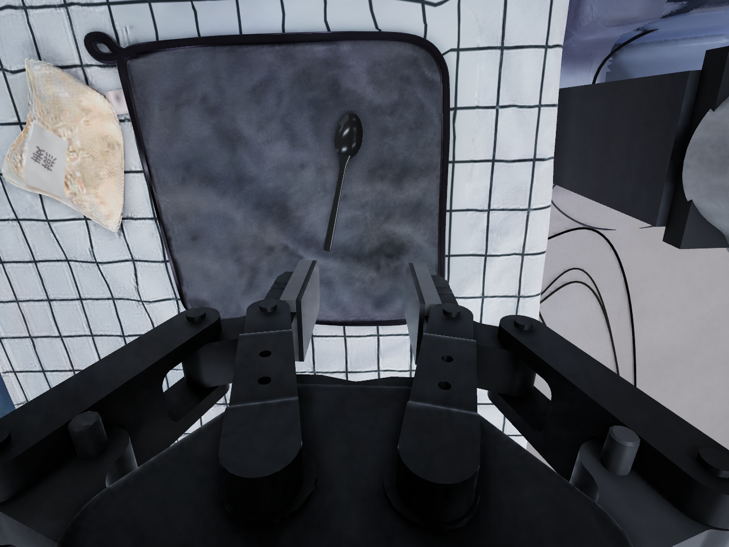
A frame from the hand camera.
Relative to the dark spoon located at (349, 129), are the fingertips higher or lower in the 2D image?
lower
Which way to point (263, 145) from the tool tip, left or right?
left
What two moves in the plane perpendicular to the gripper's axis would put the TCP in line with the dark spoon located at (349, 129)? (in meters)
0.017m left, then 0.041m up
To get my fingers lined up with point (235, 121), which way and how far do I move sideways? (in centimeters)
12.3cm left
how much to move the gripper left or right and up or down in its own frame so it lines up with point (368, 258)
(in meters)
0.001m right, then 0.085m down
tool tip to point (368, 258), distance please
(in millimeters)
268mm
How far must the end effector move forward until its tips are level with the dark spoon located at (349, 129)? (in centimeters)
25.7cm
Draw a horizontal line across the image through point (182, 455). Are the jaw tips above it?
yes
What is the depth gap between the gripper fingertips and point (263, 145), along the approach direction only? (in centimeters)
26.0cm
